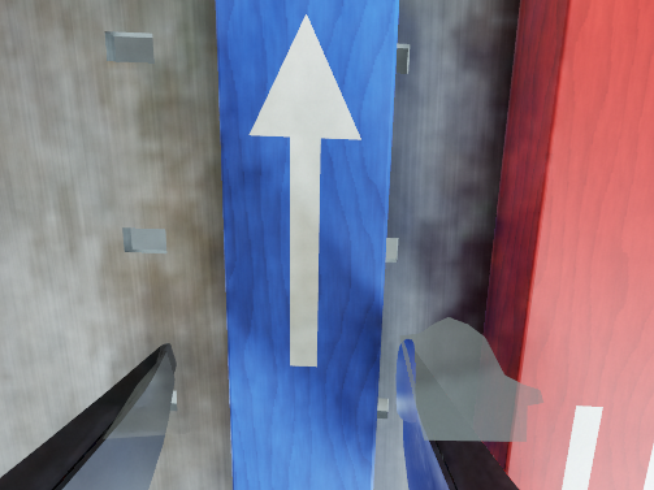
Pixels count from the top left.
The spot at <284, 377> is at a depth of 9.1 cm.
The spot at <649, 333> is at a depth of 8.2 cm.
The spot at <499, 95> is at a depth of 10.2 cm.
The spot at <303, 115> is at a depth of 7.9 cm.
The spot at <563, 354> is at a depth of 8.5 cm.
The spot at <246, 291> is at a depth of 8.8 cm.
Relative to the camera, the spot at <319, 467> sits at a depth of 9.5 cm.
